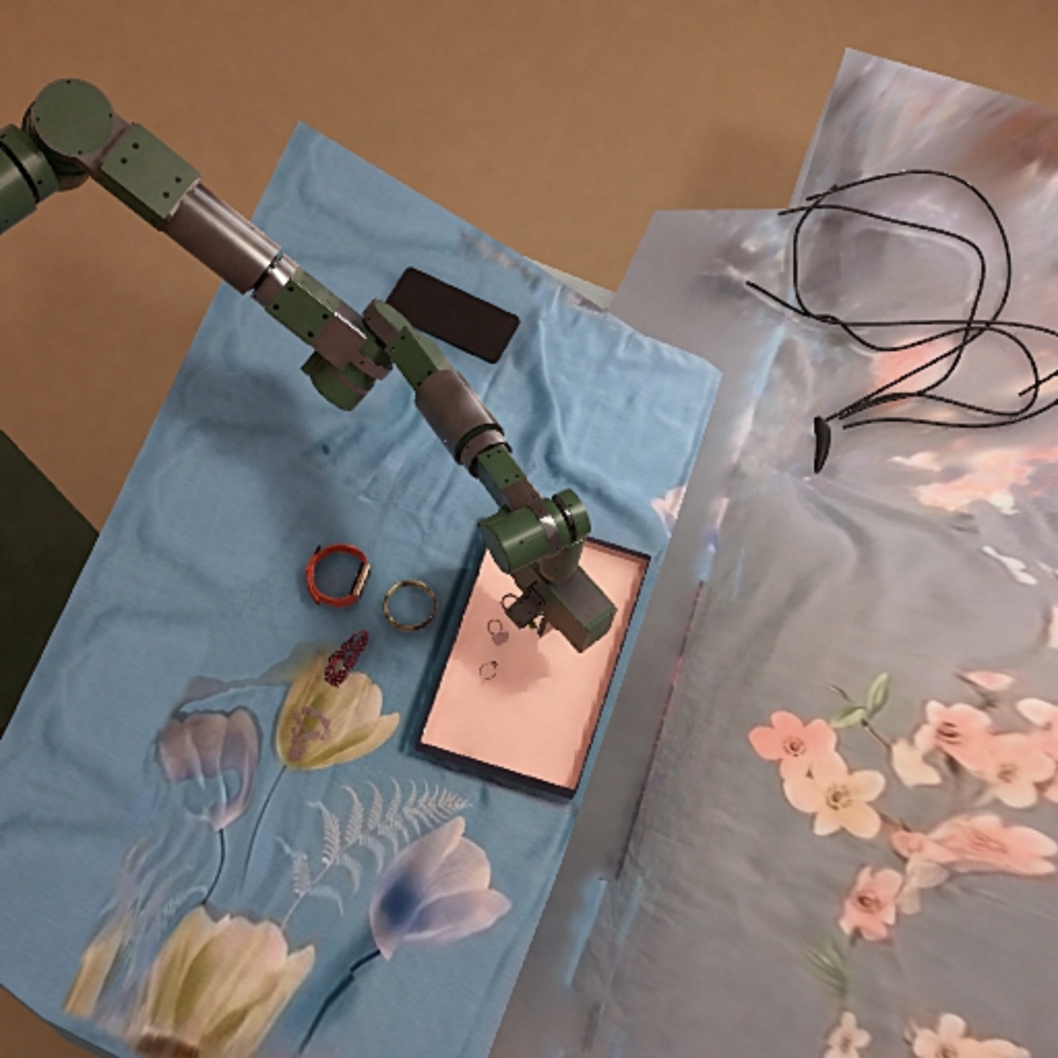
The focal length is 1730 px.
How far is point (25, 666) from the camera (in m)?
2.451
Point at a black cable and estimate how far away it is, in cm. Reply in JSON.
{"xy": [821, 453], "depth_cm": 220.7}
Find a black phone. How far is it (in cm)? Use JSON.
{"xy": [455, 325], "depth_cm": 217.3}
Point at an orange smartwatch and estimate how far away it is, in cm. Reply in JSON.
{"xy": [317, 598], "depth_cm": 198.9}
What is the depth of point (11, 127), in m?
1.820
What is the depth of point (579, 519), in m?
1.714
